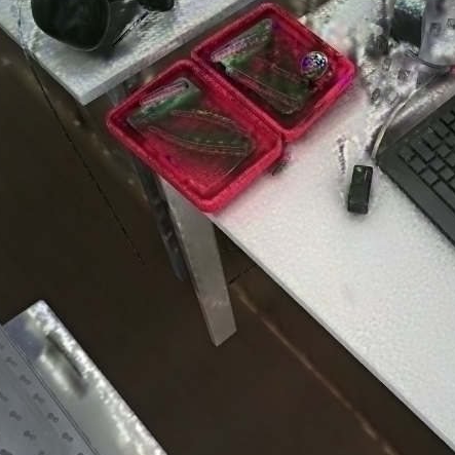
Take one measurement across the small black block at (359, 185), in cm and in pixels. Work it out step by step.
Physical size ≈ 5.5 cm
Edges: (357, 212), (362, 165)
Apparent size = √((362 − 357)² + (212 − 165)²) = 47 px
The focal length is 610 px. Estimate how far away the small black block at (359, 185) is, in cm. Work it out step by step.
Depth = focal length × physical size / apparent size = 610 × 5.5 / 47 = 71.4 cm
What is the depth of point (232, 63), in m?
0.825
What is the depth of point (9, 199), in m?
1.597
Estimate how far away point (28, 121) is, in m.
1.713
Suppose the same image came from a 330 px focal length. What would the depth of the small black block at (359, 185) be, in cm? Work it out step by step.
Depth = focal length × physical size / apparent size = 330 × 5.5 / 47 = 38.6 cm
